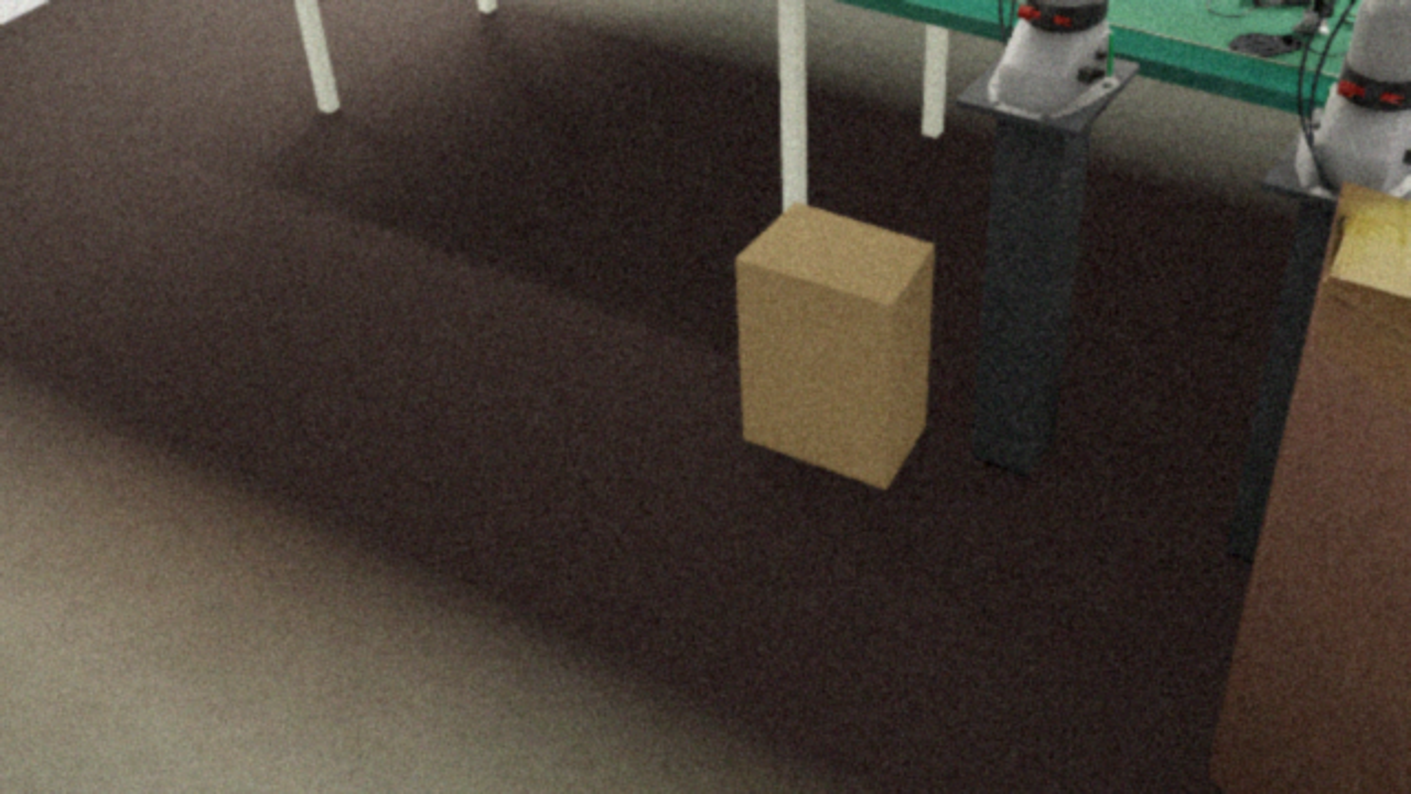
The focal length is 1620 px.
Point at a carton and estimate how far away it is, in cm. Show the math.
Location: (816, 338)
Edge pixels: (825, 467), (837, 216)
Apparent size = sqrt((837 - 825)^2 + (467 - 216)^2) = 251 px
Actual size: about 44.6 cm
Depth = focal length * actual size / apparent size = 1620 * 44.6 / 251 = 287.9 cm
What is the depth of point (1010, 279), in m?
2.594
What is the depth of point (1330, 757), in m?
2.057
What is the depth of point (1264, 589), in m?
2.064
